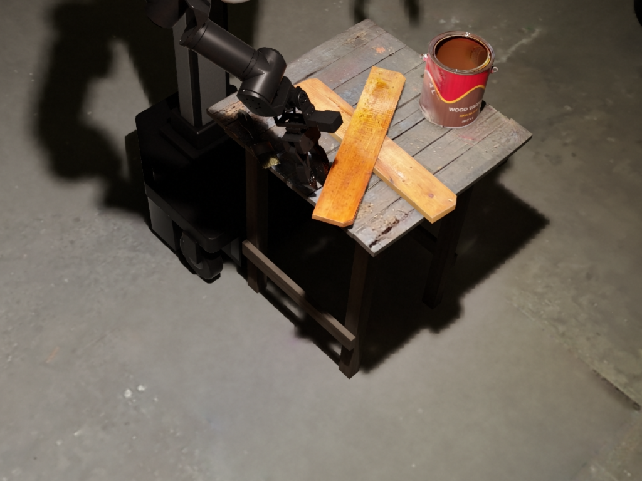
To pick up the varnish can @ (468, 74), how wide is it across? About 0.17 m.
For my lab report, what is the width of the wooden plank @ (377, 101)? I'd say 0.10 m.
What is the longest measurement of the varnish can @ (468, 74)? Roughly 0.26 m.
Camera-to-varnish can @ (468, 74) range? About 2.30 m.
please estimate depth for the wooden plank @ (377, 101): I'd estimate 2.44 m.
